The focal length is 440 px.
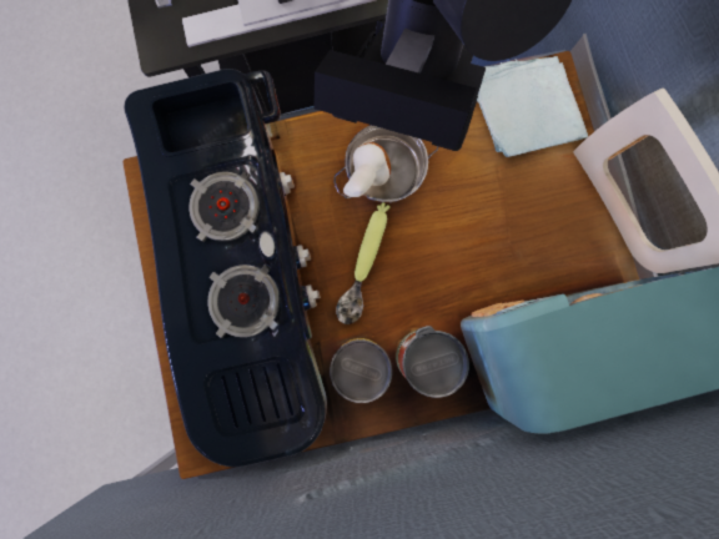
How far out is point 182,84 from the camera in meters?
0.527

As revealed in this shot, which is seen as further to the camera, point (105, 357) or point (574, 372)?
point (105, 357)

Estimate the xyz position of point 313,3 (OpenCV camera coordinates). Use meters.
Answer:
(-0.062, -0.353, 0.585)

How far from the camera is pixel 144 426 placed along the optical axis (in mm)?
1178

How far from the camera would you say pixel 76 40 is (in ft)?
4.264

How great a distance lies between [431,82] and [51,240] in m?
1.348

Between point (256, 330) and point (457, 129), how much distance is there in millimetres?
328

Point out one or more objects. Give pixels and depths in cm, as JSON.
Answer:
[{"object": "pale blue cloth", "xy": [516, 110], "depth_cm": 56.6}, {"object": "teal toy microwave", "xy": [667, 321], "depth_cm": 39.6}, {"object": "mushroom", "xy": [370, 161], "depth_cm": 51.9}, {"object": "spoon", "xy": [347, 303], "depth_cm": 54.4}, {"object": "black toy stove", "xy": [229, 197], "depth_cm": 51.0}]

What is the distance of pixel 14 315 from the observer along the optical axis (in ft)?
3.956

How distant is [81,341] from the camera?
1.201 metres

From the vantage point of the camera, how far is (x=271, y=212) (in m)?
0.511

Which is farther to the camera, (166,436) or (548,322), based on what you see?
(166,436)

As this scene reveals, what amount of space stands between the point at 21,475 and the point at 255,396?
1129 millimetres

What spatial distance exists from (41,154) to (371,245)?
1.238 metres

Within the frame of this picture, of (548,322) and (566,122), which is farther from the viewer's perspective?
(566,122)

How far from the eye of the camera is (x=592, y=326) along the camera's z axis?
1.296 ft

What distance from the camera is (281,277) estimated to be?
506mm

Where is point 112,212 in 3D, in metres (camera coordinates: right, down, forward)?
(-0.716, -0.164, 1.243)
